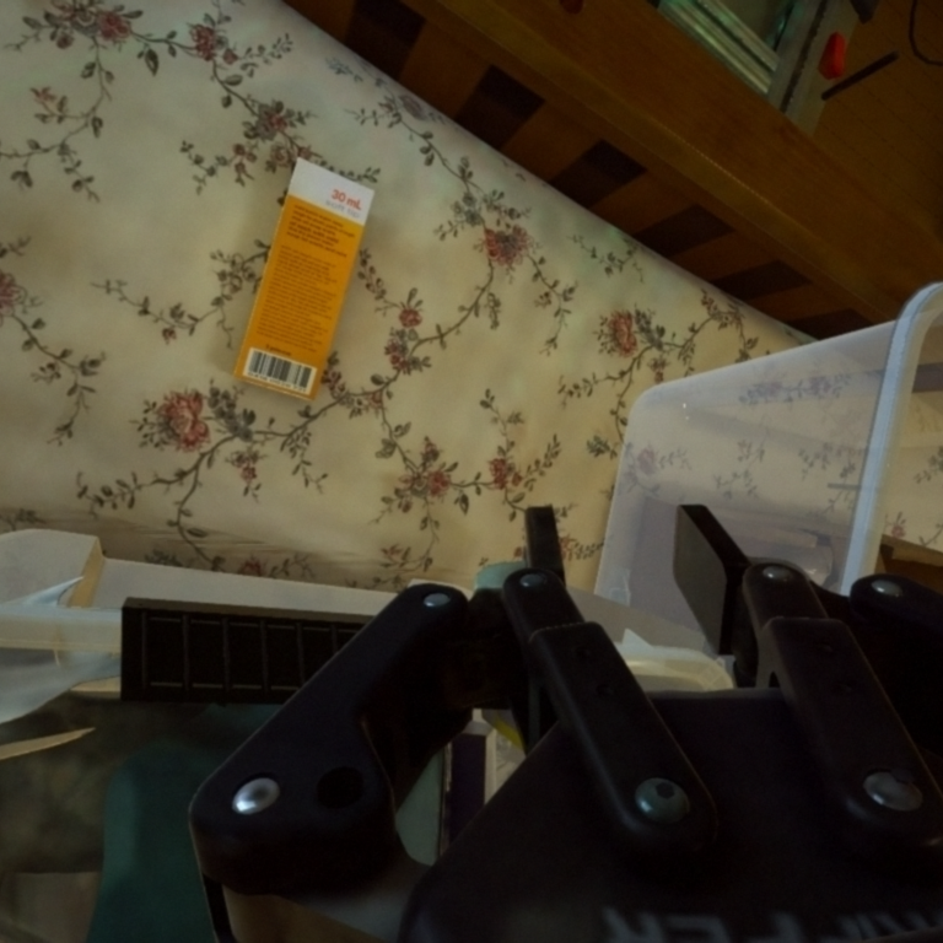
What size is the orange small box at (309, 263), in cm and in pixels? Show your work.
Real size ≈ 13.8 cm
Edge pixels: (273, 389), (336, 174)
Size in the image = √((336 − 273)² + (389 − 174)²) = 224 px
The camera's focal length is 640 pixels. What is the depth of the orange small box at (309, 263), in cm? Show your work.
Distance from the camera = focal length × real size / size in the image = 640 × 13.8 / 224 = 39.4 cm
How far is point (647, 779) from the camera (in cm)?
7.4
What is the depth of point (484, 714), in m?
0.443
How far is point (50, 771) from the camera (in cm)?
25.0
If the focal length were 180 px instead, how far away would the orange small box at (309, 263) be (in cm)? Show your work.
Distance from the camera = focal length × real size / size in the image = 180 × 13.8 / 224 = 11.1 cm
